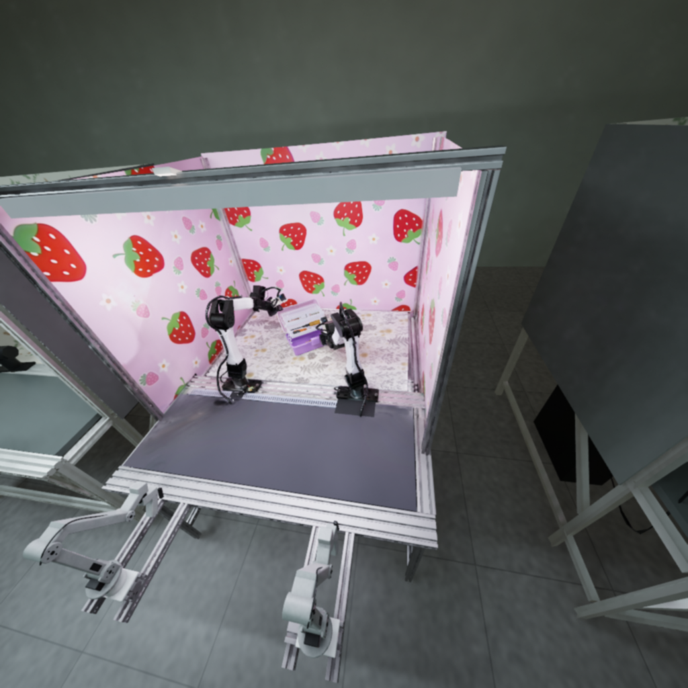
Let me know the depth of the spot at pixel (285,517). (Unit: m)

Roughly 0.907 m

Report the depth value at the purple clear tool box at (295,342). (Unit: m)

Roughly 1.627 m

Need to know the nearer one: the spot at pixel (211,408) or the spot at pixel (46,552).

The spot at pixel (46,552)

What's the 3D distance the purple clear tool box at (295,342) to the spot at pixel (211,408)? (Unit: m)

Roughly 0.586 m

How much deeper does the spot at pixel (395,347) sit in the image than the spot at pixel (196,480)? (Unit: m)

Roughly 0.502 m

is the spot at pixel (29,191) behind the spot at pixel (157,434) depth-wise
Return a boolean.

False

